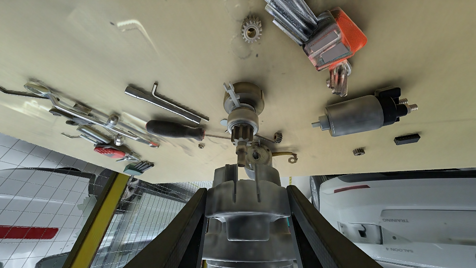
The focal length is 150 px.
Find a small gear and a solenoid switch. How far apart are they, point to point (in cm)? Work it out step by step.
Small gear: at (248, 23), depth ≈ 14.0 cm
Solenoid switch: at (346, 117), depth ≈ 20.3 cm
Difference across the image ≈ 15.9 cm
Depth difference = 20.3 - 14.0 = 6.3 cm
Total distance = √(difference across the image² + depth difference²) = √(15.9² + 6.3²) = 17.1 cm
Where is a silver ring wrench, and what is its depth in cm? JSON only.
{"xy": [31, 87], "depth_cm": 22.3}
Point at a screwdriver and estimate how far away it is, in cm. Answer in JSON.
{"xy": [154, 127], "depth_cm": 27.5}
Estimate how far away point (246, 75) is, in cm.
19.9
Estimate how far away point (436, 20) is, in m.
0.140
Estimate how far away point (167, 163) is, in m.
0.496
